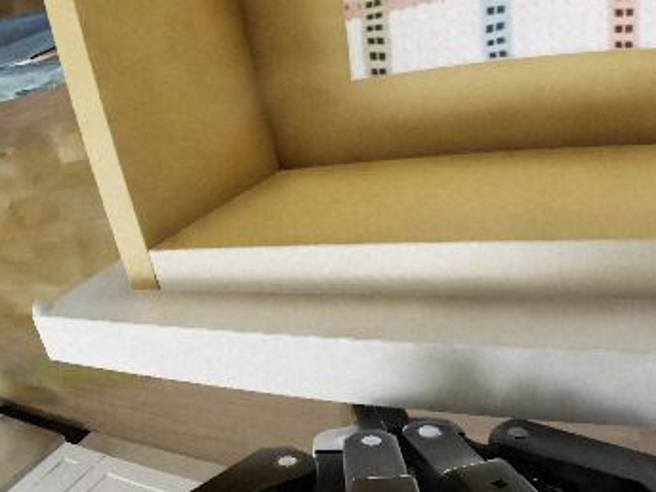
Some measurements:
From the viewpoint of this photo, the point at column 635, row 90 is 17.9 centimeters away.
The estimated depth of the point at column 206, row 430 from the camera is 159.4 centimeters.
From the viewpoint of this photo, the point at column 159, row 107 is 19.2 centimeters away.
